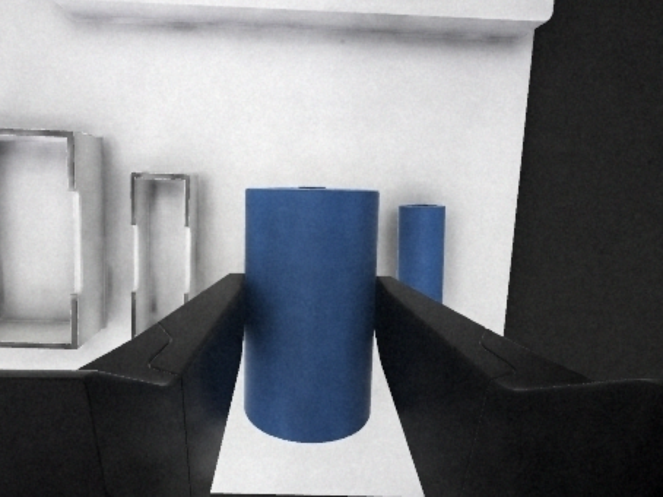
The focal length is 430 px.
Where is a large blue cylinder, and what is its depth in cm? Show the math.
Location: (284, 366)
Edge pixels: (307, 442), (312, 187)
Span in the image = √((312 - 307)² + (442 - 187)²) = 255 px
Real span ≈ 5.7 cm
Depth = focal length · real span / span in the image = 430 · 5.7 / 255 = 9.6 cm
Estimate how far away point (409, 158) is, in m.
0.147
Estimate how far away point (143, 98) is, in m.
0.143
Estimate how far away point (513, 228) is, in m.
0.150
